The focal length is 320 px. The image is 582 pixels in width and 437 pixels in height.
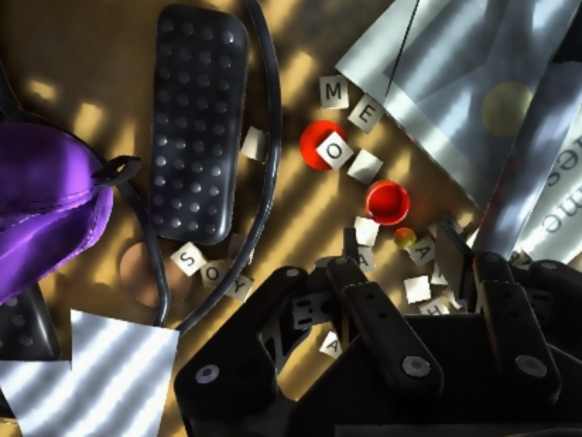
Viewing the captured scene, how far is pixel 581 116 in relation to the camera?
0.563 ft

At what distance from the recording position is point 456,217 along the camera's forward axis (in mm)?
220

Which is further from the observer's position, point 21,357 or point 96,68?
point 21,357

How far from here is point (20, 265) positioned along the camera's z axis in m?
0.236

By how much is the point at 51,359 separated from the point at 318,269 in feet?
0.879

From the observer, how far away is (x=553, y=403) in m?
0.059

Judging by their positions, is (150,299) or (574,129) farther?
(150,299)

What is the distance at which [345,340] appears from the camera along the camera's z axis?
105mm

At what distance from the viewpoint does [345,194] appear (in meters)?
0.229

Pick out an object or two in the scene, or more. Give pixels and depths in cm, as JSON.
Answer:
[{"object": "spatula", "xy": [509, 194], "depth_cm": 17.2}, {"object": "black cable", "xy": [7, 111], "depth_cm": 24.1}, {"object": "folded strip", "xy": [137, 378], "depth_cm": 27.1}]

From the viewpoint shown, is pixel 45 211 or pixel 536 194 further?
pixel 45 211

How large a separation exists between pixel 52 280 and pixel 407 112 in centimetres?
29.7

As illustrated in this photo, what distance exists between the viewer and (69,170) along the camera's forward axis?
7.86 inches

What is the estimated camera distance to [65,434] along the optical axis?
0.301m

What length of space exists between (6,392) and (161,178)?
0.234m

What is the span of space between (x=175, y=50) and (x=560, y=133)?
0.743 feet

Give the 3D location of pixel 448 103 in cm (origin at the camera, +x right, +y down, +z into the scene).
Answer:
(9.9, -7.0, 18.4)

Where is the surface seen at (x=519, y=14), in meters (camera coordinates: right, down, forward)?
(0.133, -0.118, 0.167)
